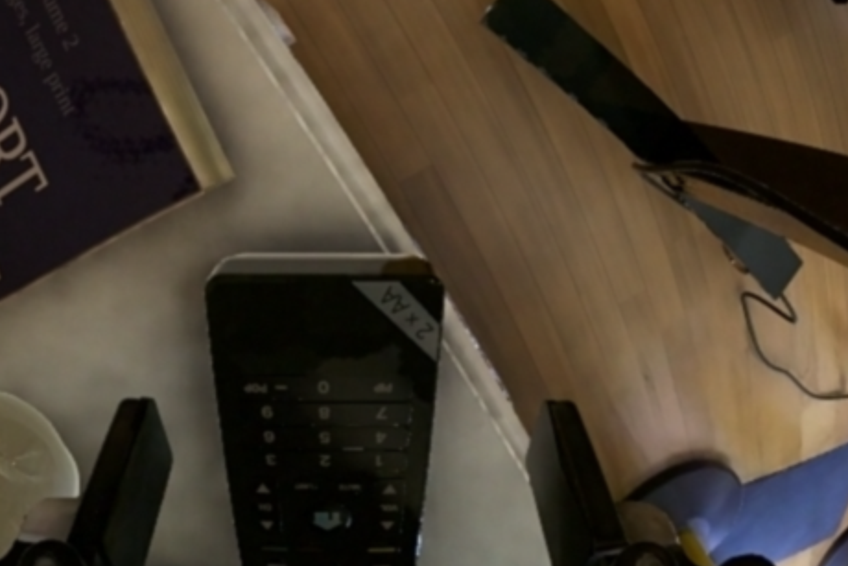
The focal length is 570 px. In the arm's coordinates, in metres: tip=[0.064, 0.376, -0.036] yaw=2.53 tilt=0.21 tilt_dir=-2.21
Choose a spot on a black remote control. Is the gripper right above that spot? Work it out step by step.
Black remote control: at (301, 338)
Going straight down, the gripper lands at: (347, 384)
Gap right in the picture ≈ -0.010 m
Gap up in the picture ≈ 0.013 m
Picture right, in the arm's axes = (cos(yaw), sin(yaw)) = (cos(2.53), sin(2.53)) = (-0.819, 0.574)
Picture up, in the arm's axes = (-sin(yaw), cos(yaw)) = (-0.574, -0.819)
Move = gap right * picture right + gap up * picture up = -0.010 * (-0.819, 0.574) + 0.013 * (-0.574, -0.819) = (0.001, -0.016) m
Target = tip + move = (0.064, 0.376) + (0.001, -0.016) = (0.065, 0.360) m
Distance to move = sqrt(0.001^2 + (-0.016)^2) = 0.016 m
Lined up (within 0.02 m)? 0.016 < 0.02, so yes
